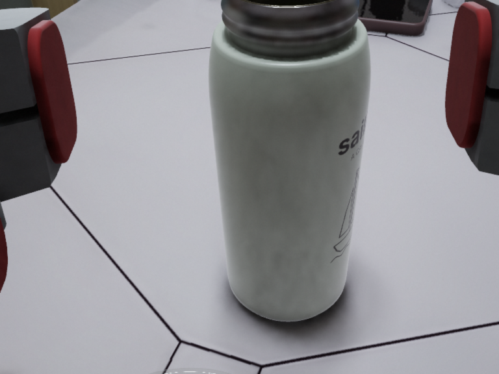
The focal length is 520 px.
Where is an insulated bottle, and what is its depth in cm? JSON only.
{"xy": [286, 261], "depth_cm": 23.3}
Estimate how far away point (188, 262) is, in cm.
30.2
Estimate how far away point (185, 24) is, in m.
0.56
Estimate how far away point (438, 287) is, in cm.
28.1
